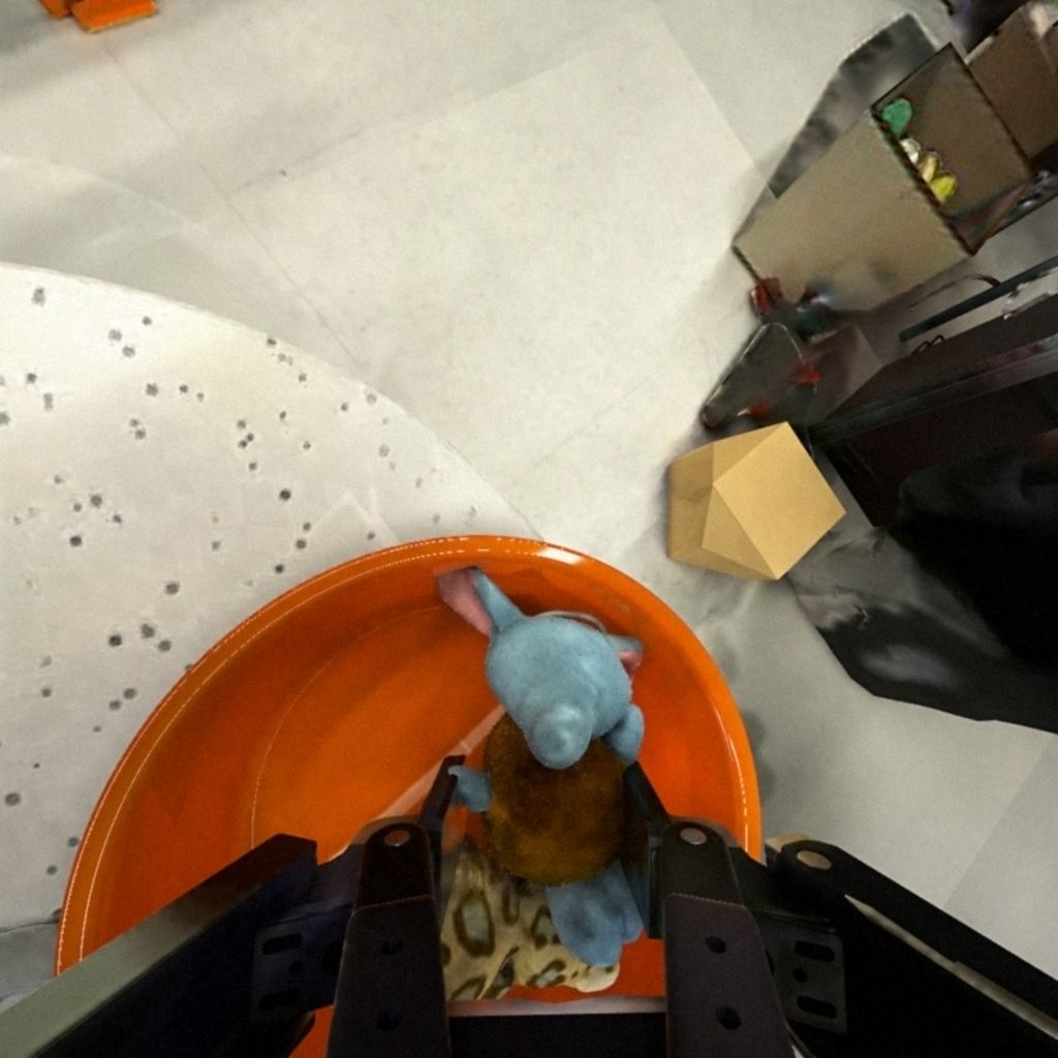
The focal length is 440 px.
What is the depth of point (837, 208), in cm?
74.0
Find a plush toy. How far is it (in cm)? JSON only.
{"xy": [559, 783], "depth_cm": 10.5}
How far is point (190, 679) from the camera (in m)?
0.094
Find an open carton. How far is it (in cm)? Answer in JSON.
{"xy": [828, 220], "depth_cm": 76.1}
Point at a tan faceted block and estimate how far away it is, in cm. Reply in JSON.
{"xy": [753, 532], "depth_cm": 65.3}
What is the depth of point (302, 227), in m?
0.698
